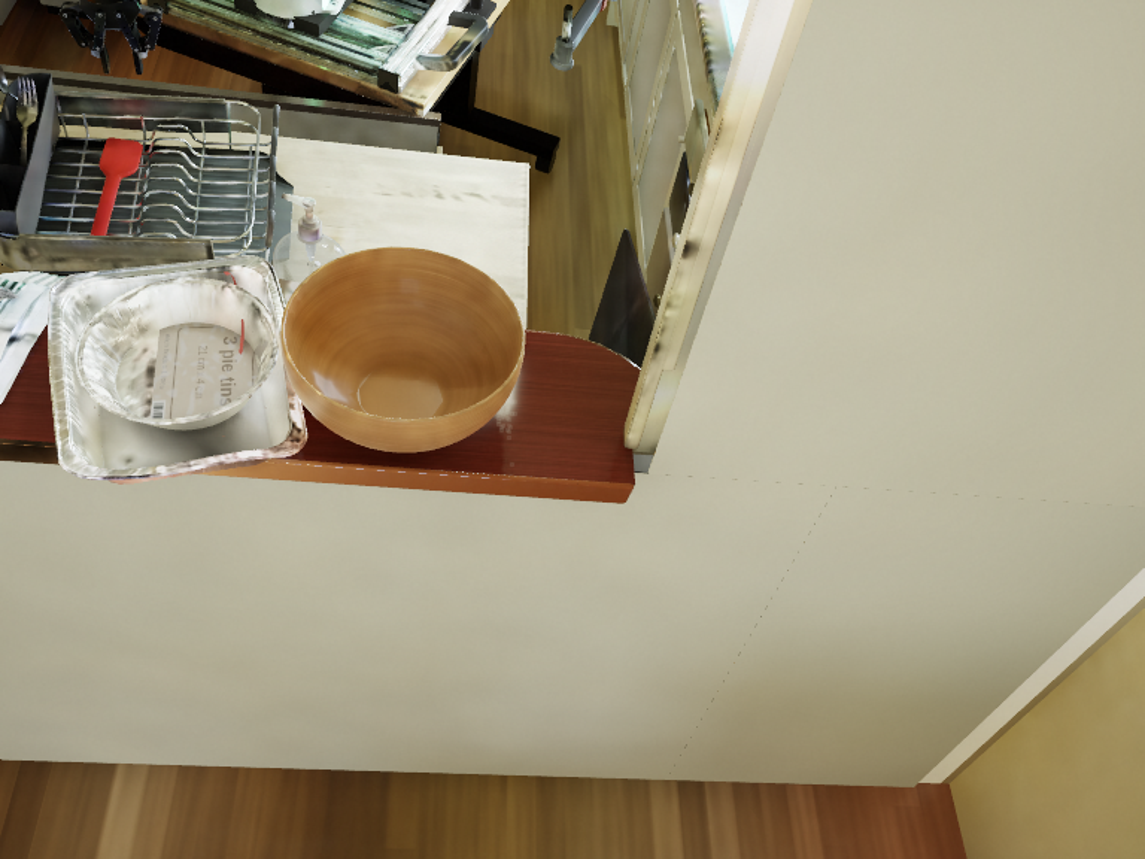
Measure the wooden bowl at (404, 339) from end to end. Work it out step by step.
Real size: about 28.3 cm
Endpoints: (282, 348), (524, 348)
Size in the image = 524 - 282 = 242 px
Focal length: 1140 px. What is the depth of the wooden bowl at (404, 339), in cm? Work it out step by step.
Depth = focal length * real size / size in the image = 1140 * 28.3 / 242 = 133.3 cm
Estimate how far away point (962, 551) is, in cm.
162.4
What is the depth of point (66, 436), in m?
1.218
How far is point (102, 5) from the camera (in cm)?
159.3
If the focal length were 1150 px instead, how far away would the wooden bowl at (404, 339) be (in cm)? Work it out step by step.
Depth = focal length * real size / size in the image = 1150 * 28.3 / 242 = 134.5 cm
